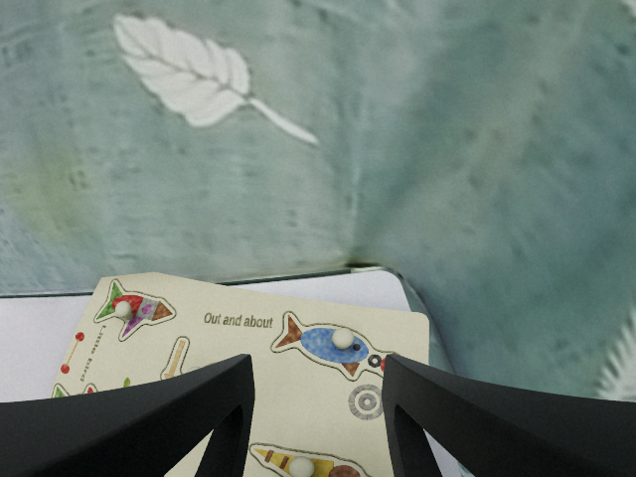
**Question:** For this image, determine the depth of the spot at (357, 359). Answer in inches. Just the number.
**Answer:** 6.2

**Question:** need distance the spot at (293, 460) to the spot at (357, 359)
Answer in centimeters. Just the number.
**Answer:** 6.3

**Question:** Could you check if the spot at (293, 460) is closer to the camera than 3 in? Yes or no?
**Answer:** No.

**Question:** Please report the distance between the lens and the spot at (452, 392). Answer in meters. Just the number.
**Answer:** 0.038

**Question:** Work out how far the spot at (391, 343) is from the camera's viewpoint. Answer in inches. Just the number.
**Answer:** 6.4

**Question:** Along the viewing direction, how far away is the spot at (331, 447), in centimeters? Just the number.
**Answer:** 12.5

